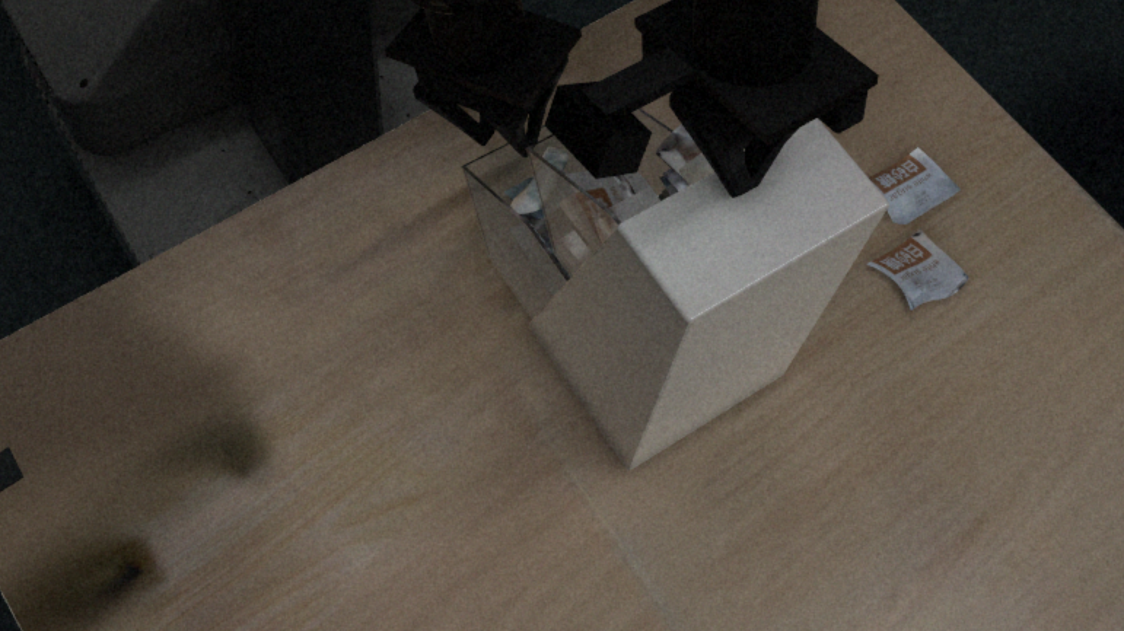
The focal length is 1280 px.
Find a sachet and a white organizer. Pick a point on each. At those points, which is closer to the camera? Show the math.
Sachet: at (920, 264), depth ~ 95.4 cm
White organizer: at (672, 365), depth ~ 69.7 cm
Comparison: 69.7 < 95.4
Answer: white organizer
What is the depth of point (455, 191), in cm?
95.3
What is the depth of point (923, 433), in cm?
89.7
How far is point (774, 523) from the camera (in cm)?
85.5
